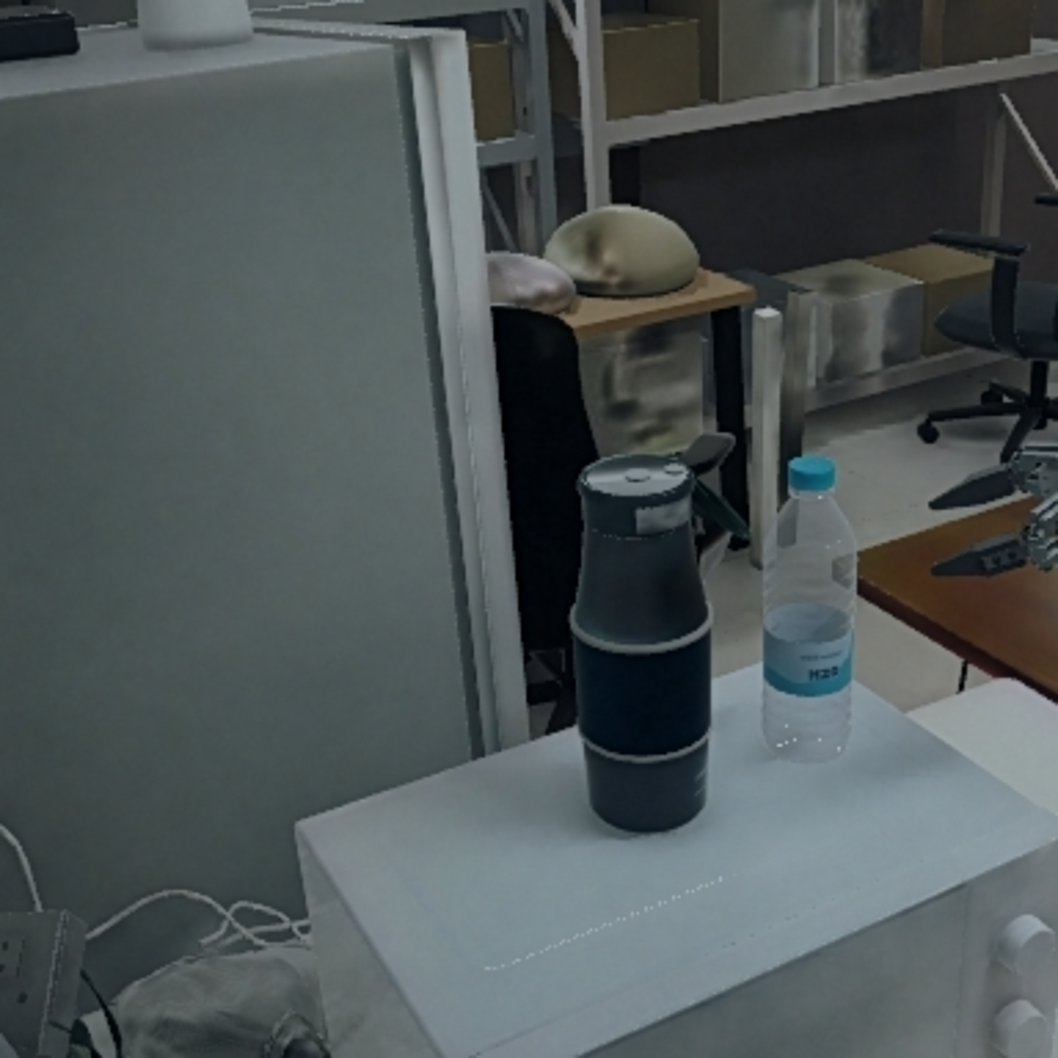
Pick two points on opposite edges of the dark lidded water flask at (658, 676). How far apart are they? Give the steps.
True span ≈ 9.0 cm
Opposite edges: (575, 681), (710, 674)
Span in pixels = √((710 - 575)² + (681 - 674)²) = 135 px
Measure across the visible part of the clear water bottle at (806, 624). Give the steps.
True span ≈ 6.4 cm
Opposite edges: (763, 624), (854, 626)
Span in pixels = √((854 - 763)² + (626 - 624)²) = 91 px
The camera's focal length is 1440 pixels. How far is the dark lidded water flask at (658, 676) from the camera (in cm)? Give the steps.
Depth = focal length · true span / span in pixels = 1440 · 9.0 / 135 = 96.0 cm
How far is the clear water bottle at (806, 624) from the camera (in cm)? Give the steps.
Depth = focal length · true span / span in pixels = 1440 · 6.4 / 91 = 101.3 cm
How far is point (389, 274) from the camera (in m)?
1.248
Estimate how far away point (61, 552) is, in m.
1.144
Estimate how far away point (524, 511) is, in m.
2.415
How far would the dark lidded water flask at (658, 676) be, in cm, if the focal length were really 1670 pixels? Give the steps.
Depth = focal length · true span / span in pixels = 1670 · 9.0 / 135 = 111.3 cm
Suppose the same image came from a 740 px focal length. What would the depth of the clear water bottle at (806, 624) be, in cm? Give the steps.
Depth = focal length · true span / span in pixels = 740 · 6.4 / 91 = 52.0 cm
